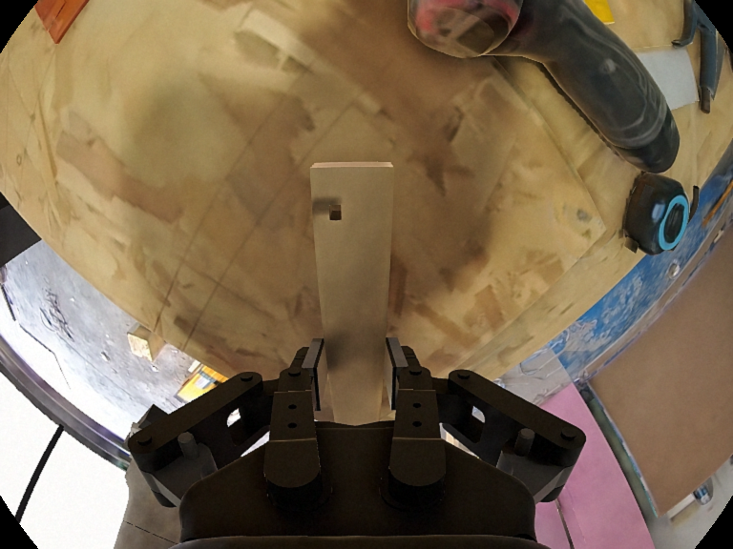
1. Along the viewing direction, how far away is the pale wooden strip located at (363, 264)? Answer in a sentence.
By my estimate, the pale wooden strip located at (363, 264) is 0.121 m from the camera.
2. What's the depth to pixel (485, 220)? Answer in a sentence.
Relative to the camera, pixel (485, 220) sits at a depth of 0.175 m.
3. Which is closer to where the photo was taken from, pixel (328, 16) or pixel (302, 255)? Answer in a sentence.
In the comparison between pixel (328, 16) and pixel (302, 255), the closer to the camera is pixel (328, 16).
